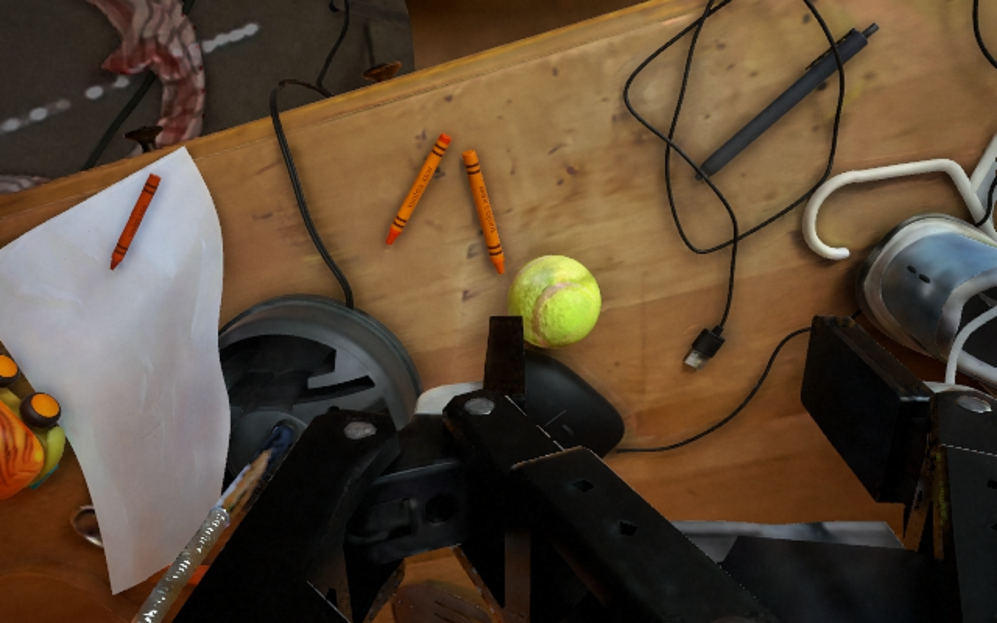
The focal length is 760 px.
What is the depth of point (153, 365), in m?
0.56
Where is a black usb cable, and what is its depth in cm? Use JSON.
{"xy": [709, 343], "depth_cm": 53.6}
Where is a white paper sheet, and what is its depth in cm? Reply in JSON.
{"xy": [49, 306], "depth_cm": 57.2}
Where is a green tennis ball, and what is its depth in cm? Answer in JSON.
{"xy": [563, 293], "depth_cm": 48.2}
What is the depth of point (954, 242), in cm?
45.0
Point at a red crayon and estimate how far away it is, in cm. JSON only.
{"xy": [125, 237], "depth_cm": 54.4}
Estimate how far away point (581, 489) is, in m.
0.09
